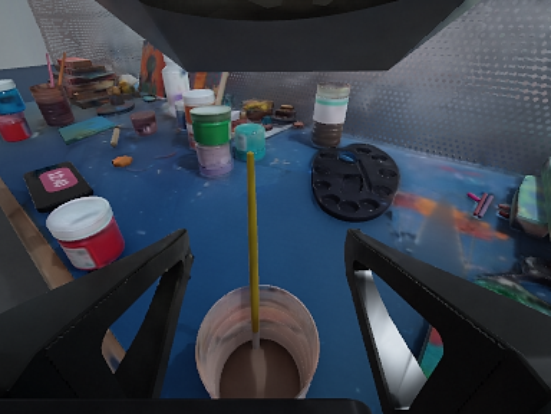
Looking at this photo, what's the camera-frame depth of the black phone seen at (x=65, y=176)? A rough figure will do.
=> 42 centimeters
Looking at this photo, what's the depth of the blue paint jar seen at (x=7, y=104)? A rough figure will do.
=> 52 centimeters
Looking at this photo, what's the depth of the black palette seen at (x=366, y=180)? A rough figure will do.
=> 43 centimeters
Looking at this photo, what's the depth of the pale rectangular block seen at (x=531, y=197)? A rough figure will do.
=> 37 centimeters
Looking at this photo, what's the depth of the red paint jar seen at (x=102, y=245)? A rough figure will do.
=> 26 centimeters
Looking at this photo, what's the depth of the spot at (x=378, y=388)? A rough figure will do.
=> 8 centimeters
